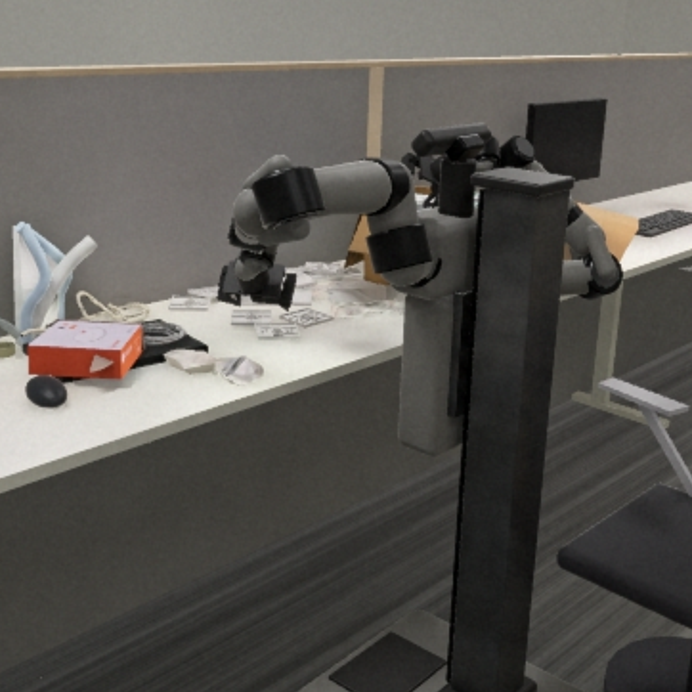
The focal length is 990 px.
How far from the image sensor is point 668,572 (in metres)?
1.930

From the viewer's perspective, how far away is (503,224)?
5.008 feet

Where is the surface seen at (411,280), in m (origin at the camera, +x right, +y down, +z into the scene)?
(0.102, -0.102, 1.531)

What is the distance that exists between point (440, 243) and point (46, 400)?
2.369 feet

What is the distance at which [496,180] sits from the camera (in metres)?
1.512

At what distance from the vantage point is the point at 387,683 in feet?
6.474

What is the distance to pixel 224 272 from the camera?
1.790 m

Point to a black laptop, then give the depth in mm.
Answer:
(190, 343), 2007 mm

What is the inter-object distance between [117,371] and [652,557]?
1.104 meters

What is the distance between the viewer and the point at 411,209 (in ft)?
4.993

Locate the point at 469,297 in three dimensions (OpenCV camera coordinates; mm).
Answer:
(202, -80, 1615)

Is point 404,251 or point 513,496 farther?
point 513,496

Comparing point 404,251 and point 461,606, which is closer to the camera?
point 404,251

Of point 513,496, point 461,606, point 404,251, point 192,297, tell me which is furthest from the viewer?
point 192,297

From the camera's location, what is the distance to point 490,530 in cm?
169.1

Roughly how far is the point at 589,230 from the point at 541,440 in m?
0.463

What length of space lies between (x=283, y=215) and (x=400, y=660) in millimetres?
1113

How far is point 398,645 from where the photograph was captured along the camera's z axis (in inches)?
82.16
